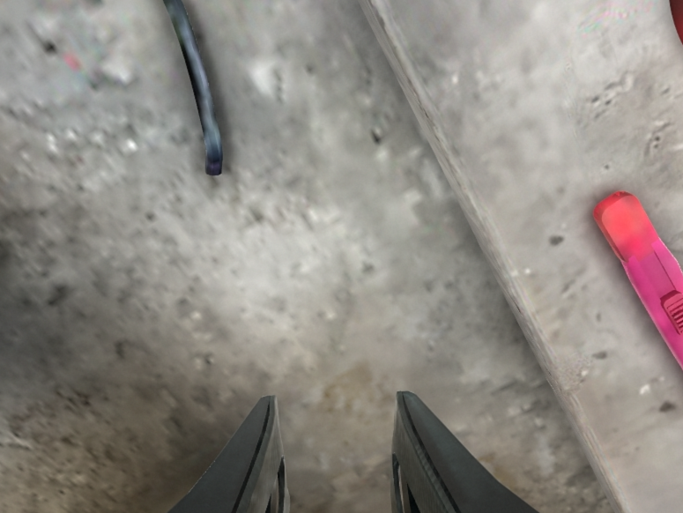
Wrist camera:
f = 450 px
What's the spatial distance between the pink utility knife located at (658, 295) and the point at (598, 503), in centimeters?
17.2 cm
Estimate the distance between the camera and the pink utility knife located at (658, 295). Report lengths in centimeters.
16.3 cm
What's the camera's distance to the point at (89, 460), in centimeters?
23.4 cm
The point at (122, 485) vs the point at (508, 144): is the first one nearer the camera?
Nope
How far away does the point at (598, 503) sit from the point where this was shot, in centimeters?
26.8 cm
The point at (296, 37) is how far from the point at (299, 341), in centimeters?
13.0 cm
